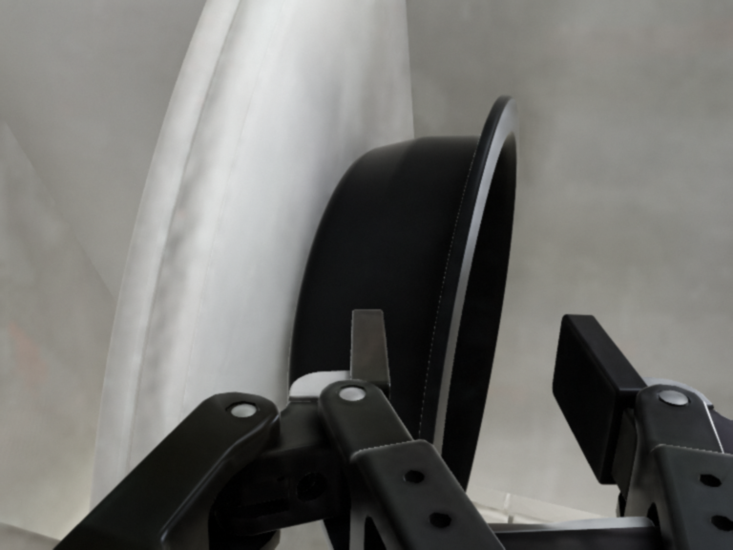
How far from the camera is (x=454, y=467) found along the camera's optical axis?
12.47 inches

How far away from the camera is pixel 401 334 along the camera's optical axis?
207 mm

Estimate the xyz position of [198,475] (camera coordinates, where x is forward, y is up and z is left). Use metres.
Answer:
(0.100, -0.028, 0.024)

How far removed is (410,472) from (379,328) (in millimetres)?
60

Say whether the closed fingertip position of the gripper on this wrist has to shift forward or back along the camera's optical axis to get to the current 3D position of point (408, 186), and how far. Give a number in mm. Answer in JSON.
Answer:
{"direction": "forward", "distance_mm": 55}

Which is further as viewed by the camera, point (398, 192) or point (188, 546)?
point (398, 192)

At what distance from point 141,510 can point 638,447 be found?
0.080m

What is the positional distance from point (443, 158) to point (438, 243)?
39mm

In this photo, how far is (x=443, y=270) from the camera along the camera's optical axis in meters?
0.207

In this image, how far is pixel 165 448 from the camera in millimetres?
106

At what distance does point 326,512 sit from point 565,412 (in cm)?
6.6

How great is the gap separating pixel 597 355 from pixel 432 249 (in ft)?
0.244

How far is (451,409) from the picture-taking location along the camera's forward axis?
339 millimetres

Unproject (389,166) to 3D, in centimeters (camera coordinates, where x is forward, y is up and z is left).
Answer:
(23.8, 3.6, -0.8)

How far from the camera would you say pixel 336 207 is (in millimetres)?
234

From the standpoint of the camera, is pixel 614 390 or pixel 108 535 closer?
pixel 108 535

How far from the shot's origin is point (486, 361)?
34.8 centimetres

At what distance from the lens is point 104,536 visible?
8.8 cm

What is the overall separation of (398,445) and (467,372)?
250 millimetres

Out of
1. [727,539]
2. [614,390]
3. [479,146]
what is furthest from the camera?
[479,146]

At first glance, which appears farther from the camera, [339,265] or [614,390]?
[339,265]

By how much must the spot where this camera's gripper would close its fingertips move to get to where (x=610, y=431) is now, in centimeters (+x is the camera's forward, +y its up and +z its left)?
(-3.6, -1.2, -2.2)

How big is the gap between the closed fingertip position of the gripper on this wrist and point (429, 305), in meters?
0.035

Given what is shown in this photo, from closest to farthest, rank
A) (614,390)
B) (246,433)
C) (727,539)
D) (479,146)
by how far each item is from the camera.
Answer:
1. (727,539)
2. (246,433)
3. (614,390)
4. (479,146)

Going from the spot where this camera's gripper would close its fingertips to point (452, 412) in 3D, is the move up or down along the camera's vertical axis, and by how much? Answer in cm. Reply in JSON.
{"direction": "down", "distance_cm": 4.8}

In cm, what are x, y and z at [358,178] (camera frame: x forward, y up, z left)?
(24.1, 3.3, 0.3)

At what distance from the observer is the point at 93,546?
0.086 m
